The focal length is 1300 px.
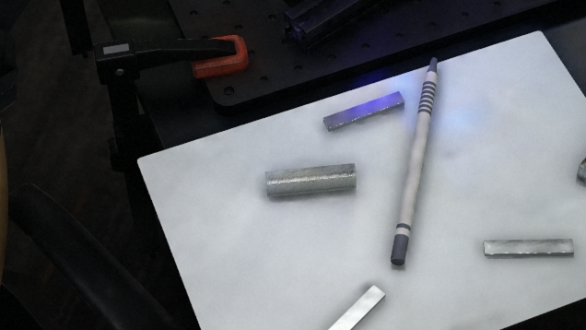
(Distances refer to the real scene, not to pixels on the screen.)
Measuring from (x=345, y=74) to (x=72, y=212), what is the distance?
0.918m

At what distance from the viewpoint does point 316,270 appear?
31.98 inches

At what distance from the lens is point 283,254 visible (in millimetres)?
819

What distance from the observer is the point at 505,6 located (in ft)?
3.027

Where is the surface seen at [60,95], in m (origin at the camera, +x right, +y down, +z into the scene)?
(-0.334, -0.100, 1.859)

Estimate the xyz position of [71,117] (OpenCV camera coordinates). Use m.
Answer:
(-0.314, -0.067, 1.836)

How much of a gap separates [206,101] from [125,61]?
0.065 m

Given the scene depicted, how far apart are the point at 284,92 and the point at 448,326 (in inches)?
8.11

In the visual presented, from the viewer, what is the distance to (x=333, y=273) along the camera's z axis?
81.1 centimetres

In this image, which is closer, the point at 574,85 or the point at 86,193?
the point at 574,85

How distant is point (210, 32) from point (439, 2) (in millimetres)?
165

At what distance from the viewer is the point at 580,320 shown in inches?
64.25

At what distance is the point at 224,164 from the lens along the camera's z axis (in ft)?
2.823

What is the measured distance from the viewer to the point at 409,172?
0.841 m

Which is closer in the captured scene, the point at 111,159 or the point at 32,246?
the point at 111,159

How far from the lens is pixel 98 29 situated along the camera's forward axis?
1927mm

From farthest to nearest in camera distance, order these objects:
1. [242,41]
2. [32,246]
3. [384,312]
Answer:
[32,246] → [242,41] → [384,312]

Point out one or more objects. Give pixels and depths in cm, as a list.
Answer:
- pen (414, 159): 84.7 cm
- grey metal bar (385, 101): 88.0 cm
- black chair (112, 288): 95.7 cm
